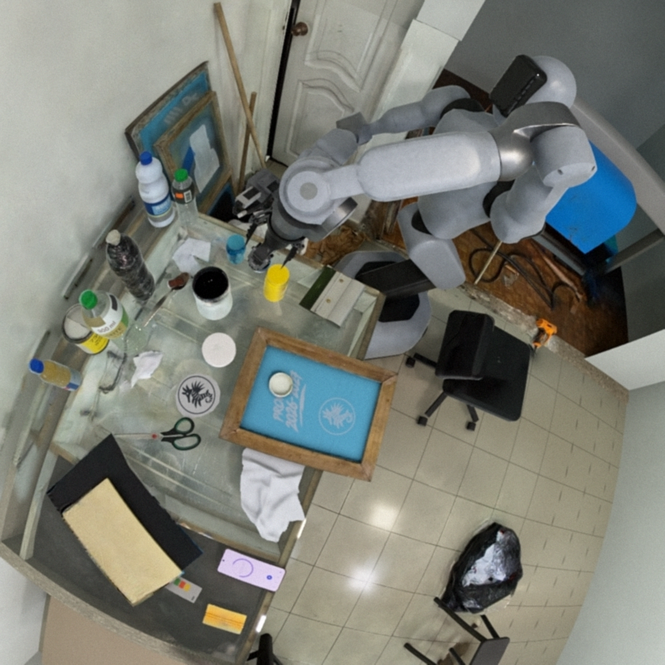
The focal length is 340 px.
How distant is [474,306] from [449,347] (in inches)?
30.85

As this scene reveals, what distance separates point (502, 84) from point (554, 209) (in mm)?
1167

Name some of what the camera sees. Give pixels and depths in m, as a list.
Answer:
- black plastic bottle [139,278]: 0.709 m
- smartphone [261,577]: 0.667 m
- yellow jar [275,276]: 0.803 m
- office chair [470,352]: 1.243 m
- white bleach bottle [163,212]: 0.823 m

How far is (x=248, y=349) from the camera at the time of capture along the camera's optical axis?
32.44 inches

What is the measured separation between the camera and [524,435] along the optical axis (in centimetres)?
187.0

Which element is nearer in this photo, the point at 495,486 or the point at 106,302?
the point at 106,302

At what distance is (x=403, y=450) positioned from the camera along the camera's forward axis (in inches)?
65.92

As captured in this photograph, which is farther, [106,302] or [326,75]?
[326,75]

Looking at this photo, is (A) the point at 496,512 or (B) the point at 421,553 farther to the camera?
(A) the point at 496,512

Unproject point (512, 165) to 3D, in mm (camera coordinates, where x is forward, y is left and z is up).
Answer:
(353, -227, 212)

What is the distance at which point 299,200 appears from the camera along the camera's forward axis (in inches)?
15.81

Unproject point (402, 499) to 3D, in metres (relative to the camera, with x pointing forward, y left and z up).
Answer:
(1.594, -0.365, -0.867)

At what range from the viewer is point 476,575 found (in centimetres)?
138.5

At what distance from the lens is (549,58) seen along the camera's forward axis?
439mm

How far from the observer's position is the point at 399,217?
3.605 ft

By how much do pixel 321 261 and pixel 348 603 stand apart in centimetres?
185.7

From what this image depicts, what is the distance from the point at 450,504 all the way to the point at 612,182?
74.33 inches

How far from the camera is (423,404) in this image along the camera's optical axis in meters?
1.772
